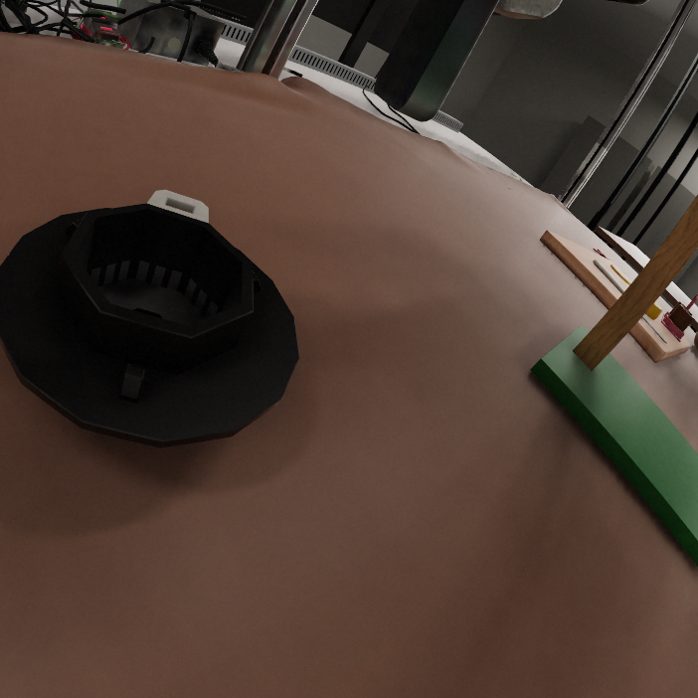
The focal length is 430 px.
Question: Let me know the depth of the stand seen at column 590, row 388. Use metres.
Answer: The depth is 0.241 metres.

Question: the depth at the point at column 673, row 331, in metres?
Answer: I'd say 0.563 metres.

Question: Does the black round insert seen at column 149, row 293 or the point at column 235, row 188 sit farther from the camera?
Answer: Farther: the point at column 235, row 188

